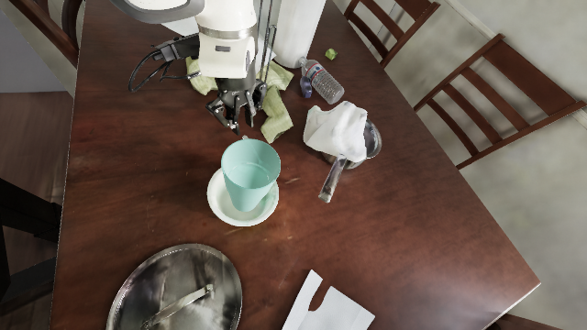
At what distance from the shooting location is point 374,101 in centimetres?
75.9

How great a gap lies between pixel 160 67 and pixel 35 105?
144.4cm

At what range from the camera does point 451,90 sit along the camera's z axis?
105.7cm

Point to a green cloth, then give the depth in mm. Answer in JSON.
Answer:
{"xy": [272, 99], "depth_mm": 566}

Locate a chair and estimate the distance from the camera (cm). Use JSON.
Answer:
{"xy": [501, 55], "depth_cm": 91.0}

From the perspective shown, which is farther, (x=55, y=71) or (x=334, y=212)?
(x=55, y=71)

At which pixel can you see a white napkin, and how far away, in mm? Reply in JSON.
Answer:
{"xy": [337, 311], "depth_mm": 397}

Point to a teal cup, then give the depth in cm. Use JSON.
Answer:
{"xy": [246, 184], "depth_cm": 45.1}

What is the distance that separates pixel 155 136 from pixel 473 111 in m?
1.296

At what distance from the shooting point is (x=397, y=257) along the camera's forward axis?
488 millimetres

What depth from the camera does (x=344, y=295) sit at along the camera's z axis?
0.412 metres

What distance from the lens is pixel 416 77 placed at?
1.341 meters

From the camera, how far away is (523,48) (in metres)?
0.896

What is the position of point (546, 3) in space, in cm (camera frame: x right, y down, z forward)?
(97.7, -62.6, 82.1)

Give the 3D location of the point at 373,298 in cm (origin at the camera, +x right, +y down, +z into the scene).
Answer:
(16.2, 27.0, 43.0)

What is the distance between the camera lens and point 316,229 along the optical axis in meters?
0.470

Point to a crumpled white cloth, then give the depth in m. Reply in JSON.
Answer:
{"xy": [342, 138], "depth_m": 0.484}

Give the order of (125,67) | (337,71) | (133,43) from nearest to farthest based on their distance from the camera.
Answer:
(125,67) < (133,43) < (337,71)

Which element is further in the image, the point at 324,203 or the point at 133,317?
the point at 324,203

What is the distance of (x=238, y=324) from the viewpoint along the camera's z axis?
35.3 cm

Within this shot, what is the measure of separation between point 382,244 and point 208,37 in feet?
1.728

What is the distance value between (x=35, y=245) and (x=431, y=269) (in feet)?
4.876
